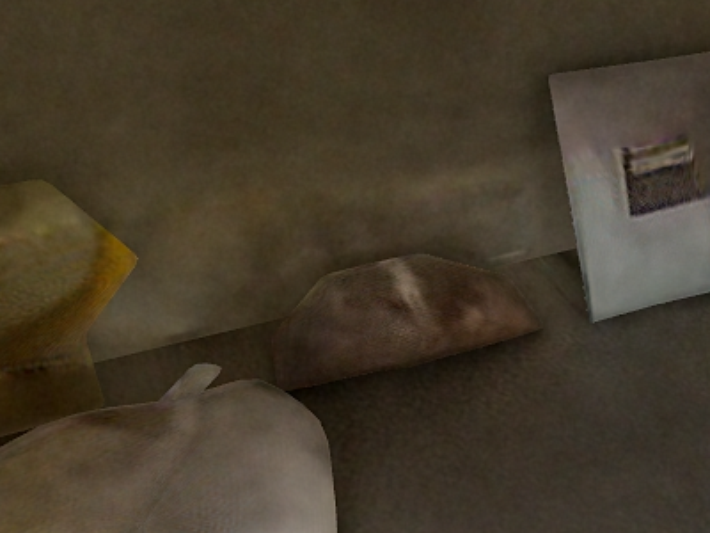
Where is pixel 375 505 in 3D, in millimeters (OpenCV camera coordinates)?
(11, 108, 396)

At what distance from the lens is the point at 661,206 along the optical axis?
1.636 ft

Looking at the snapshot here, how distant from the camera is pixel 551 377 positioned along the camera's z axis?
463 millimetres

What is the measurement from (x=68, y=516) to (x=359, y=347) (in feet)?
0.618

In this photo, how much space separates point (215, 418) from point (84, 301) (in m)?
0.092

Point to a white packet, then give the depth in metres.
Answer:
[661, 183], 0.497 metres

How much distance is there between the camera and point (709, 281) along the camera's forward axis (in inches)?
20.43

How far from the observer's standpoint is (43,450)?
1.009 ft

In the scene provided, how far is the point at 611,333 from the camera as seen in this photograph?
1.619 ft

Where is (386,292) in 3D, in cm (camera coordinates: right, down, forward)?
(1.8, 1.4, 46.0)

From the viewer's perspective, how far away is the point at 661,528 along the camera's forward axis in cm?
37.6

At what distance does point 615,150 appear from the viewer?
19.13 inches

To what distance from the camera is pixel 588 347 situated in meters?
0.483
